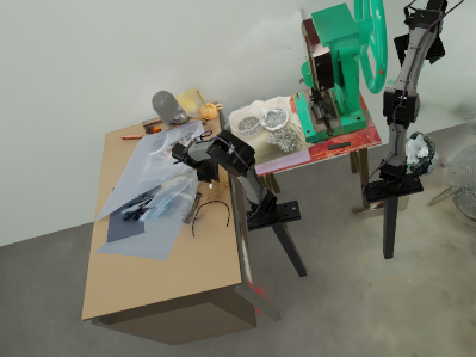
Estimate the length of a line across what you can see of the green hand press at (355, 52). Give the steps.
Actual size ≈ 28.6 cm
Opposite edges: (304, 48), (387, 56)
Apparent size = √((387 - 304)² + (56 - 48)²) = 83 px
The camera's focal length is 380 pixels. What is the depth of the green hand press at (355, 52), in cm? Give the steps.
Depth = focal length × actual size / apparent size = 380 × 28.6 / 83 = 130.9 cm
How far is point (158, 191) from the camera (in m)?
1.622
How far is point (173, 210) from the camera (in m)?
1.541
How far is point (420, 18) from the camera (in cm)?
104.3
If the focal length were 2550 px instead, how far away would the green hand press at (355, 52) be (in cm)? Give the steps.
Depth = focal length × actual size / apparent size = 2550 × 28.6 / 83 = 878.7 cm
